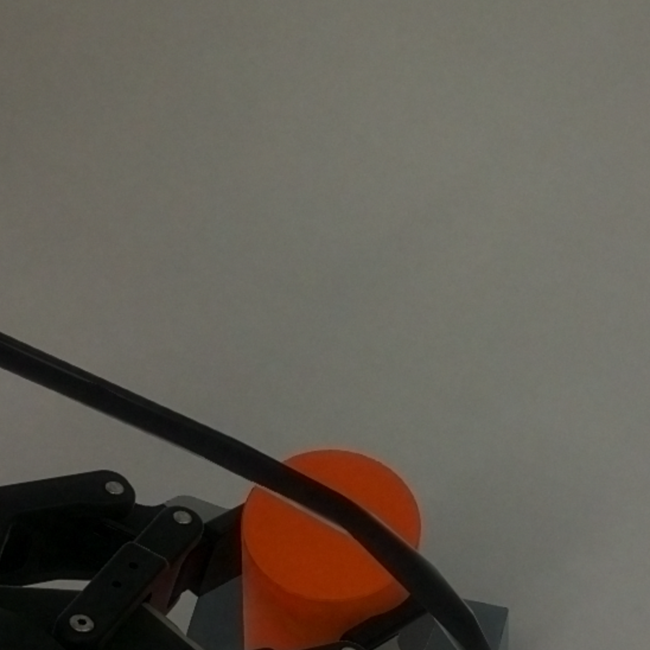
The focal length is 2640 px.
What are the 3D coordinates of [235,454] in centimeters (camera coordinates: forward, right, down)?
(39.1, -1.3, 1.9)

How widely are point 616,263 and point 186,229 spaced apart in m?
0.153

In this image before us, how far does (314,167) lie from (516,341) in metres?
0.104

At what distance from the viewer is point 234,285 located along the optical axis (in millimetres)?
928

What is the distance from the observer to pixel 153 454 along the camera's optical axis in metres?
0.892

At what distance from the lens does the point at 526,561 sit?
861 millimetres

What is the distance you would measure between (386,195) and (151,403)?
564mm

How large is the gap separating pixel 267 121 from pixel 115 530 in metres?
0.326

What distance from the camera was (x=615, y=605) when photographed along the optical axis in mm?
850

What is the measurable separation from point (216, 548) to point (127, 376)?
0.243 m

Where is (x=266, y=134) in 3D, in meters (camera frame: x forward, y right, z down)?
(0.963, -0.021, -0.069)

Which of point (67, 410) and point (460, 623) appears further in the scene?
point (67, 410)

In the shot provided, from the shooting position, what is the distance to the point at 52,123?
0.971 metres

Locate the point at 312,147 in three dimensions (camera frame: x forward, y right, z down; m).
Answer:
(0.959, -0.004, -0.064)

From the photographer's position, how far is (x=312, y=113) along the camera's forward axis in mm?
967

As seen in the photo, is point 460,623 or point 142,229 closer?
point 460,623

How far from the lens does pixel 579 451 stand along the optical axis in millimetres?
882

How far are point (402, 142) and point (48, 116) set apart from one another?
0.131 metres

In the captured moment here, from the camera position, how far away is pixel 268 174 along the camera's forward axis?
95.3cm

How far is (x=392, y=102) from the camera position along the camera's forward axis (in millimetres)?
968
